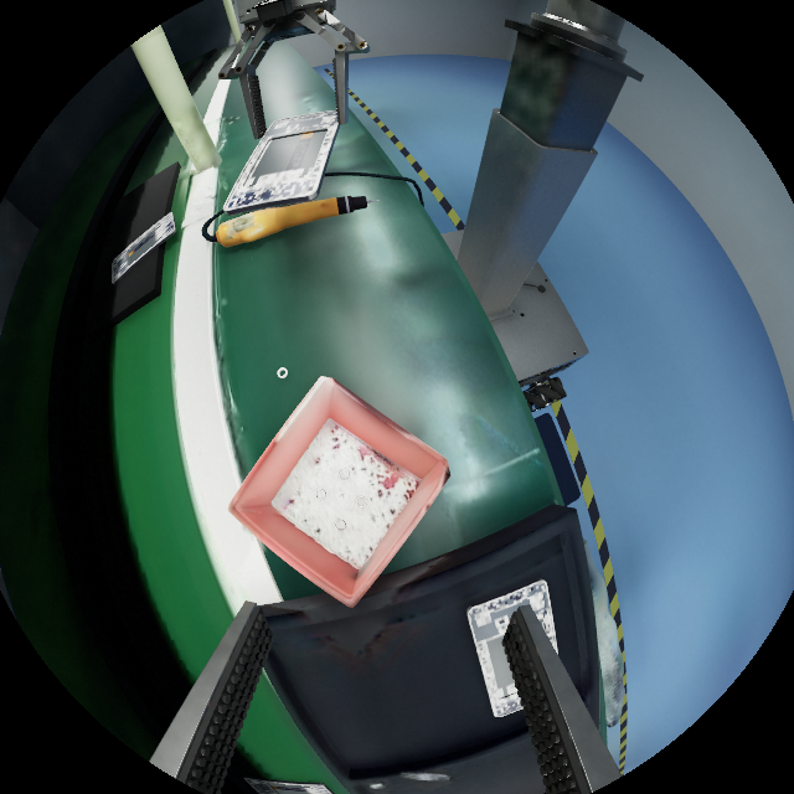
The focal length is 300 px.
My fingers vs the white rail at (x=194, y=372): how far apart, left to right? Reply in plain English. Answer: Should be 23.2 cm left.
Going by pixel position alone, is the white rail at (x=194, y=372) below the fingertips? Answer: No.
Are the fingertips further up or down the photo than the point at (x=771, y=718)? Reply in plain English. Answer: In the photo, the fingertips appear further up.
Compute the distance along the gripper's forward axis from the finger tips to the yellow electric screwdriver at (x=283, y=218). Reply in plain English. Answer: 28.6 cm along the approach axis.
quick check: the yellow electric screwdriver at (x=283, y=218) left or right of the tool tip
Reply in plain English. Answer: Left, no doubt.
